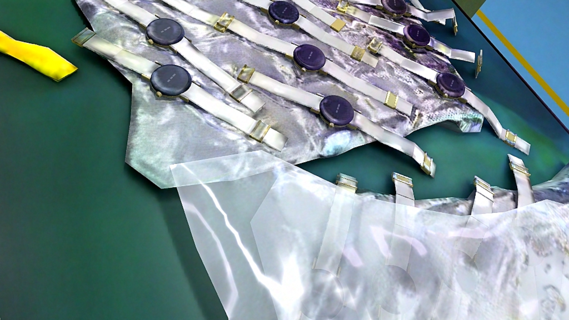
Is the surface at (101, 162) nearer to the point the photo was taken from than the watch seen at (185, 7)? Reply YES or NO.
YES

Distance from camera: which is greater, the surface at (413, 23) or the surface at (20, 173)? Answer in a sentence.
The surface at (413, 23) is the farther one.

If I'm looking through this camera, how far away is the surface at (182, 237) in inches? Answer in a sentence.
It's roughly 10.8 inches from the lens.

What's the z-distance of the surface at (399, 196) from the camera in inches? Tell me briefly.
Approximately 12.2 inches.

What depth does the camera see the surface at (101, 167) at in inches? Answer in a sentence.
The surface at (101, 167) sits about 11.3 inches away.

